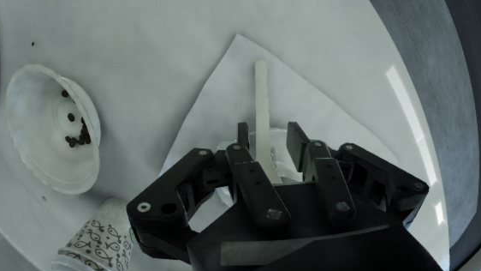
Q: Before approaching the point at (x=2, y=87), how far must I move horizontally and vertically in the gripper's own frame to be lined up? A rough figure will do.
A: left 39 centimetres, then up 3 centimetres
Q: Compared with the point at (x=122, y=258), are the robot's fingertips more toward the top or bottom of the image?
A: top
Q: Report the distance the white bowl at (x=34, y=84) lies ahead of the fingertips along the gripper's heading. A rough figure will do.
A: 4 centimetres
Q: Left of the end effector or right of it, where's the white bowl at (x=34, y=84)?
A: left
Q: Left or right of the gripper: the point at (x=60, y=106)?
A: left
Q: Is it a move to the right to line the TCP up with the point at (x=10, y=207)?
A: no
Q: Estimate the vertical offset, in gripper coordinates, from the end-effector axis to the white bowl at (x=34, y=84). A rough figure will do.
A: up 4 centimetres
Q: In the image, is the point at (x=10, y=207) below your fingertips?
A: yes
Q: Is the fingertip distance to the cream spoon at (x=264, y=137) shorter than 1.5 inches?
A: yes
